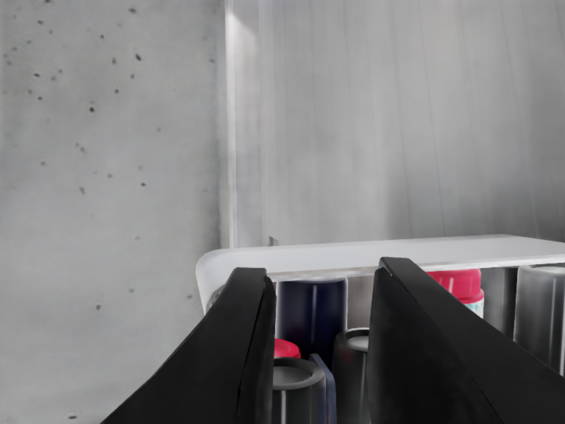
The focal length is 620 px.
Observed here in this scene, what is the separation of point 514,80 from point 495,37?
0.01 meters

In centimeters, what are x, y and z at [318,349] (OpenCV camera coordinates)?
(0.7, 2.8, 12.6)

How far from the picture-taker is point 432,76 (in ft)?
0.62

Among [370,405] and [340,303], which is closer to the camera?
[370,405]

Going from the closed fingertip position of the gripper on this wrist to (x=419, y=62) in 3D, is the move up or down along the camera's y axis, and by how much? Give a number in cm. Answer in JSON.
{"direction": "up", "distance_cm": 6.1}

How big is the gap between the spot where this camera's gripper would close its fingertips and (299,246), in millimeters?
44

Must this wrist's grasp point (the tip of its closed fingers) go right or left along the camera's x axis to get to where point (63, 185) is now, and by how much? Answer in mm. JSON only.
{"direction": "left", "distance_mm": 267}

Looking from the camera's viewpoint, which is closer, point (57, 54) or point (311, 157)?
point (311, 157)

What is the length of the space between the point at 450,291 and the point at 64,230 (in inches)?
27.38

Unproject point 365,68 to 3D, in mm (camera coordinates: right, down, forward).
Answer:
(31, -53, 233)

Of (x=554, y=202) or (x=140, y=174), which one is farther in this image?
(x=140, y=174)

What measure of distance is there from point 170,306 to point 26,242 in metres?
0.19

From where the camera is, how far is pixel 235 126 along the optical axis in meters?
0.36

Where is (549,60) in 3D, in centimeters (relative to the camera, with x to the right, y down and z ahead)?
(6.1, -3.5, 14.3)

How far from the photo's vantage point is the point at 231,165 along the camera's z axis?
1.199ft

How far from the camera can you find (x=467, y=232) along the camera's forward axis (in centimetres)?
17.6

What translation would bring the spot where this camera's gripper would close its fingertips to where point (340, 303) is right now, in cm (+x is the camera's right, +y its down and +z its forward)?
(0.6, 0.4, 3.5)

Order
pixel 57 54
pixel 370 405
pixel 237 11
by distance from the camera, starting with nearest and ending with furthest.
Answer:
pixel 370 405 → pixel 237 11 → pixel 57 54

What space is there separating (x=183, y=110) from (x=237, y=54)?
43.4cm

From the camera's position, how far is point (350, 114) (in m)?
0.25

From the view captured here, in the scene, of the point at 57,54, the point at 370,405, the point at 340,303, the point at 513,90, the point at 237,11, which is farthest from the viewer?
the point at 57,54

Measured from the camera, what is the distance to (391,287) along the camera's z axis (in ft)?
0.24

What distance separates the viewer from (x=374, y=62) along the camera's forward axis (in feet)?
0.74

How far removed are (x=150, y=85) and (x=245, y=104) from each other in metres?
0.43

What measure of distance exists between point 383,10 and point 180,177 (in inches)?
23.35

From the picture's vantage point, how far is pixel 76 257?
75.5 cm

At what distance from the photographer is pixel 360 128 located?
0.785ft
